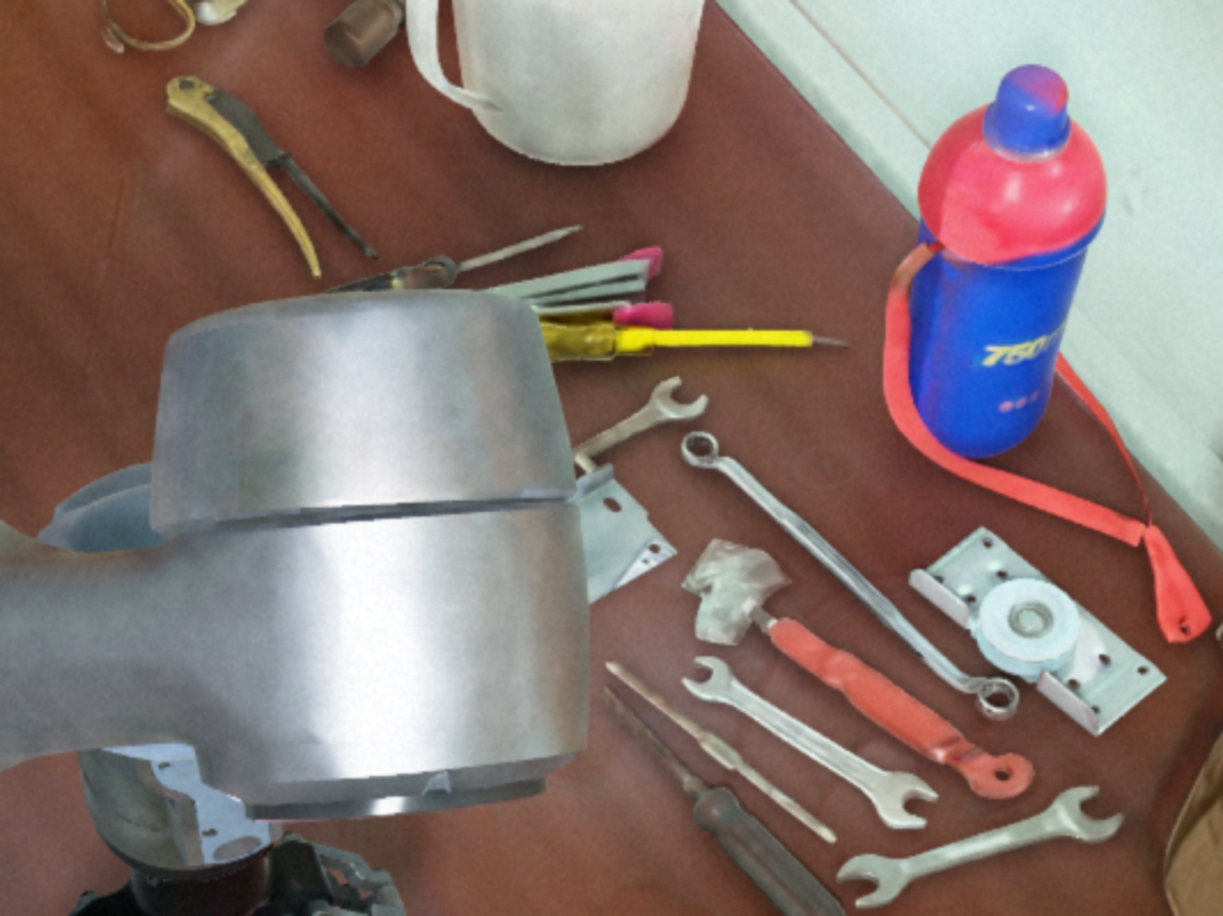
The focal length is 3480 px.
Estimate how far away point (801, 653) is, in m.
1.561
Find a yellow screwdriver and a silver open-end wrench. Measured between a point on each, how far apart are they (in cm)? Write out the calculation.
Yellow screwdriver: at (600, 347), depth ~ 167.1 cm
Silver open-end wrench: at (728, 692), depth ~ 155.3 cm
Gap in the image plane ~ 16.6 cm
Depth gap = 167.1 - 155.3 = 11.8 cm
Distance = sqrt(gap in the image plane**2 + depth gap**2) = sqrt(16.6**2 + 11.8**2) = 20.4 cm
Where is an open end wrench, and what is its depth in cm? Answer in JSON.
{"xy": [643, 418], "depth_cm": 165.3}
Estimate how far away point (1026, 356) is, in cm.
157.9
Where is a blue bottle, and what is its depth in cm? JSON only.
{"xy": [948, 361], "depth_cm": 158.8}
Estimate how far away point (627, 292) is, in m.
1.690
